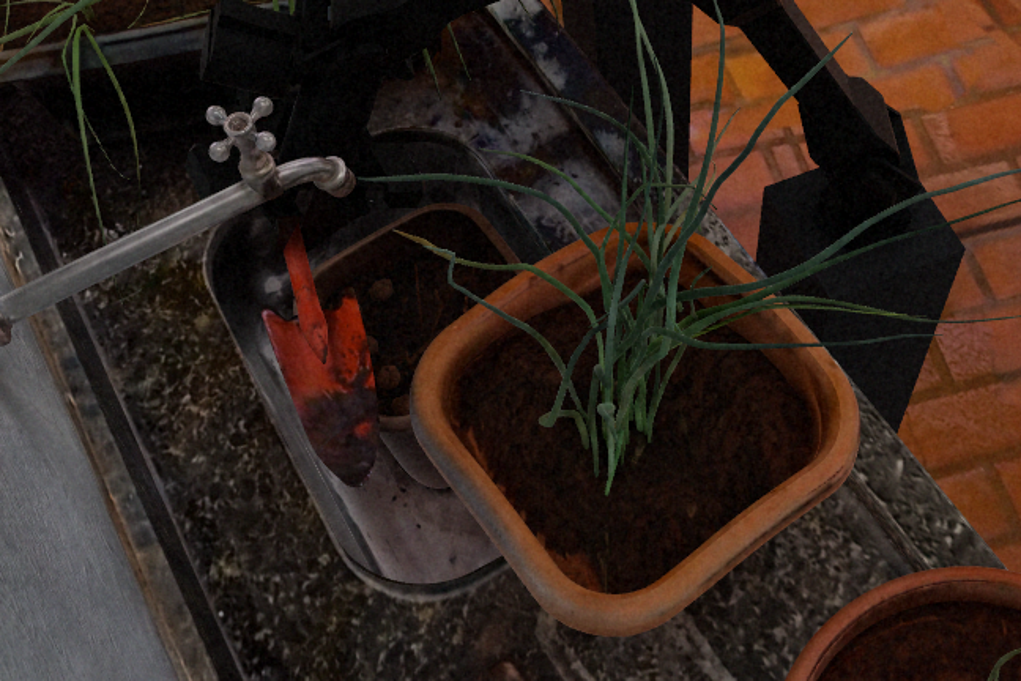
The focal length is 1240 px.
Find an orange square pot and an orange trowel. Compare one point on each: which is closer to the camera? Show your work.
Orange square pot: pixel (586, 424), depth ≈ 85.3 cm
Orange trowel: pixel (331, 350), depth ≈ 103.0 cm
Compare the depths: 85.3 < 103.0
Answer: orange square pot
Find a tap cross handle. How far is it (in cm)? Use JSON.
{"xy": [243, 130], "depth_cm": 78.8}
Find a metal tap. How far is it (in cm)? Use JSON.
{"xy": [325, 174], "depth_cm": 85.9}
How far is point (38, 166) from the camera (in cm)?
125.1
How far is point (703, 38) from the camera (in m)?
2.44
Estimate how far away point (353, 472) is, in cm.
98.5
